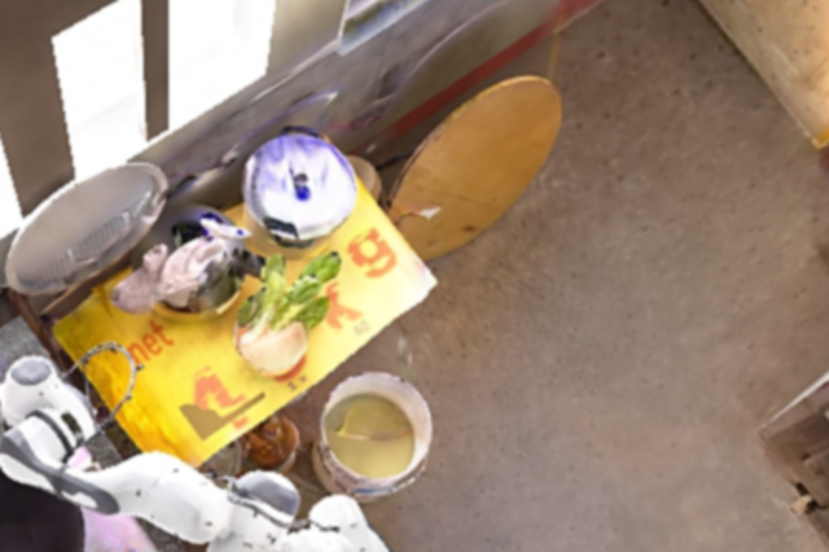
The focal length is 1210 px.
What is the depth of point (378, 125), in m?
3.614
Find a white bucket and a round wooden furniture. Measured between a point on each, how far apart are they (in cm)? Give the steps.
White bucket: pixel (353, 462), depth ≈ 326.4 cm
Round wooden furniture: pixel (448, 207), depth ≈ 351.5 cm
Difference in the image plane ≈ 76.1 cm
Depth difference = 351.5 − 326.4 = 25.1 cm
Total distance = √(difference in the image plane² + depth difference²) = √(76.1² + 25.1²) = 80.1 cm
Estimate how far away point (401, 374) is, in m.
3.578
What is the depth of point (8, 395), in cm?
209.0
